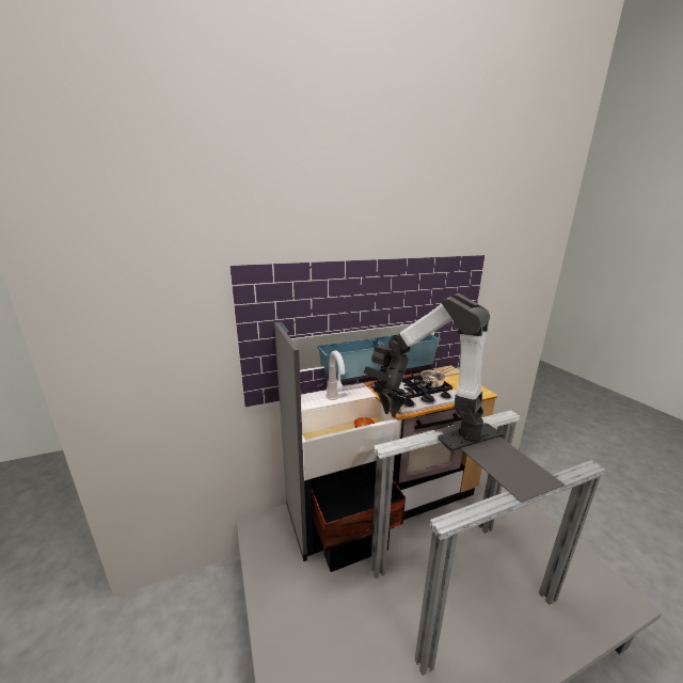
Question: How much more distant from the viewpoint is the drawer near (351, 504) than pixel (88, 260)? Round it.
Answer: Compared with pixel (88, 260), the drawer near (351, 504) is farther from the lens by 0.3m.

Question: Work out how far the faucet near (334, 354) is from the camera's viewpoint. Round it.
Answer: The depth of the faucet near (334, 354) is 1.2m.

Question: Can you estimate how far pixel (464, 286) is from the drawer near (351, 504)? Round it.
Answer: A string stretched from the drawer near (351, 504) to pixel (464, 286) would measure 1.0m.

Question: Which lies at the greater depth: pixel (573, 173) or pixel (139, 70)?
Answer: Between pixel (573, 173) and pixel (139, 70), the greater distance from the camera belongs to pixel (573, 173).

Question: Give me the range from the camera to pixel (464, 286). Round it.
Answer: The range from the camera to pixel (464, 286) is 1.4m.

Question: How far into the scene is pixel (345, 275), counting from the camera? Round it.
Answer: In this image, the depth of pixel (345, 275) is roughly 1.2m.

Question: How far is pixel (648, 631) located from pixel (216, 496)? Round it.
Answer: A straight line from pixel (648, 631) to pixel (216, 496) would be 1.7m long.

